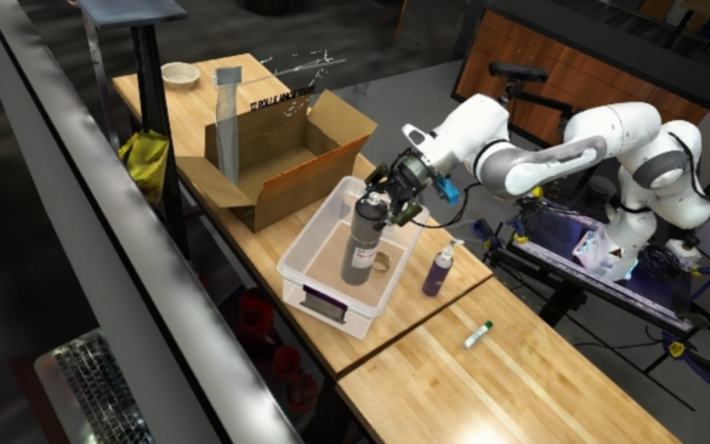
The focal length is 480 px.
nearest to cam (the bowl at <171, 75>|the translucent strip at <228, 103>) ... The translucent strip
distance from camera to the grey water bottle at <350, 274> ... 111cm
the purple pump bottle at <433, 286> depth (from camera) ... 130cm
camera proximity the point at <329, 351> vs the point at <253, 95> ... The point at <329, 351>
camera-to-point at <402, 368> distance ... 117cm
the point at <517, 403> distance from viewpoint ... 115cm
